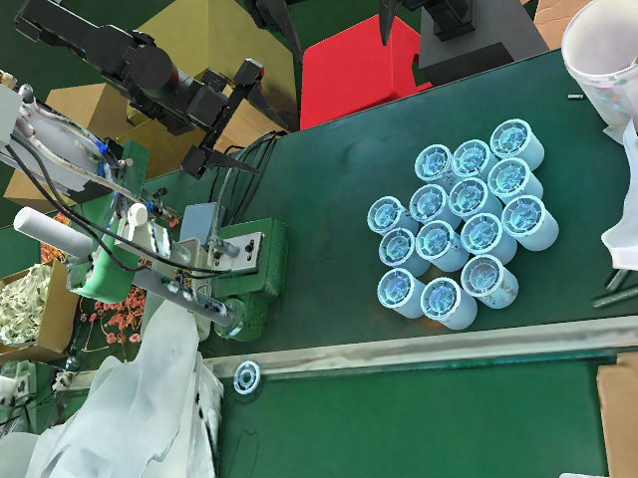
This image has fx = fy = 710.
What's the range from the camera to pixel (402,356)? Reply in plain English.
The camera is separated from pixel (402,356) by 0.939 m.
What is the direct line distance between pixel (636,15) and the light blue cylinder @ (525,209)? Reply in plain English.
distance from pixel (636,15) to the light blue cylinder @ (525,209) is roughly 0.258 m
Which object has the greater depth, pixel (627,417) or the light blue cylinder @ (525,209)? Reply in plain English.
Comparing how far pixel (627,417) and the light blue cylinder @ (525,209) are from the camera, the farther is the light blue cylinder @ (525,209).
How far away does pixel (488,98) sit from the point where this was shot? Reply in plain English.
The scene depth at pixel (488,98) is 1.027 m.
